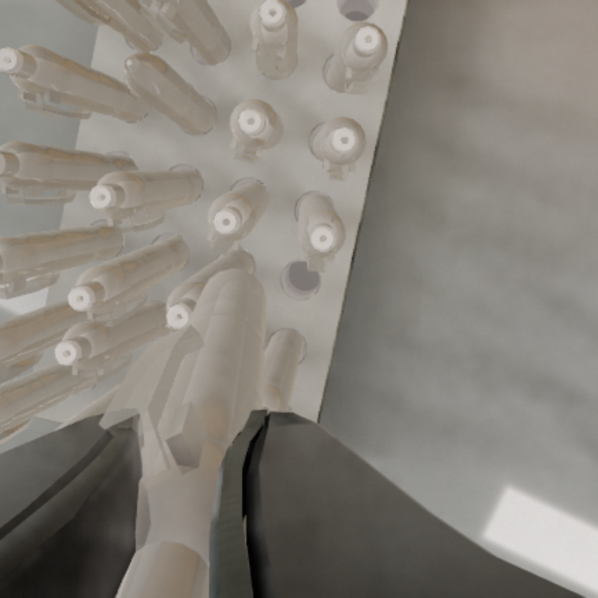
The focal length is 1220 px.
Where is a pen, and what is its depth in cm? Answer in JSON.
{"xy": [40, 170], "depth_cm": 23.3}
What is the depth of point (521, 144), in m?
0.35
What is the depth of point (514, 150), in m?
0.35
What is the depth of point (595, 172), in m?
0.35
